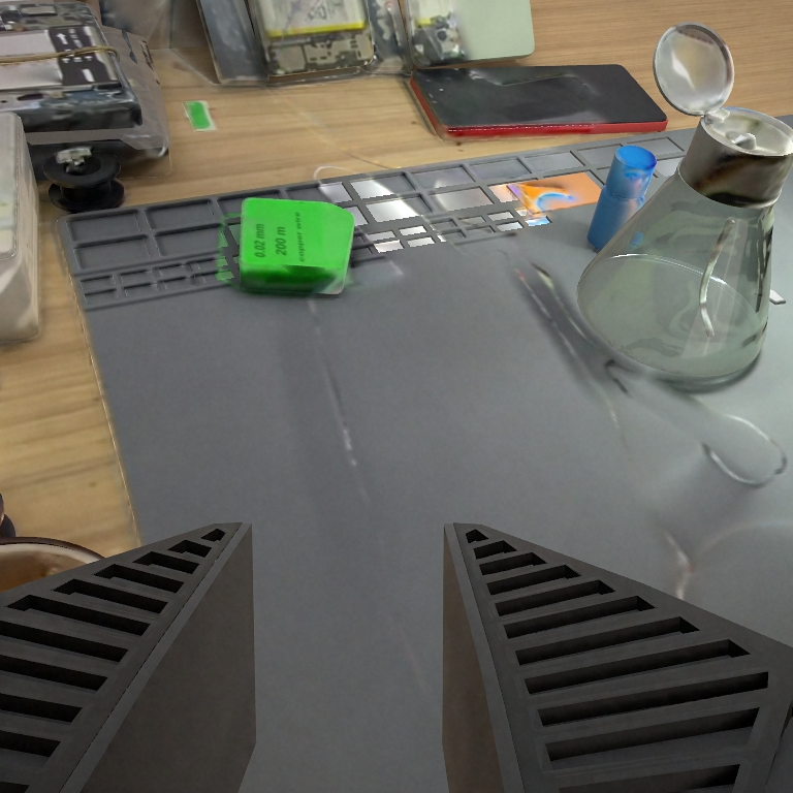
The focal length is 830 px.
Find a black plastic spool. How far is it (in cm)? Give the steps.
Location: (80, 180)
Edges: (51, 183), (117, 174)
Size in the image = √((117 - 51)² + (183 - 174)²) = 67 px
True size ≈ 2.8 cm
Depth = focal length · true size / size in the image = 830 · 2.8 / 67 = 34.7 cm
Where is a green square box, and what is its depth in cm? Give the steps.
Location: (320, 255)
Edges: (239, 242), (350, 249)
Size in the image = √((350 - 239)² + (249 - 242)²) = 111 px
True size ≈ 4.6 cm
Depth = focal length · true size / size in the image = 830 · 4.6 / 111 = 34.4 cm
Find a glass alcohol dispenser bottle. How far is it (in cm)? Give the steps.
Location: (717, 256)
Edges: (653, 367), (738, 107)
Size in the image = √((738 - 653)² + (367 - 107)²) = 274 px
True size ≈ 10.2 cm
Depth = focal length · true size / size in the image = 830 · 10.2 / 274 = 30.9 cm
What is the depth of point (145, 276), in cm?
34.7
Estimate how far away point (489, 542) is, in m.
0.09
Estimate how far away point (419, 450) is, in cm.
29.4
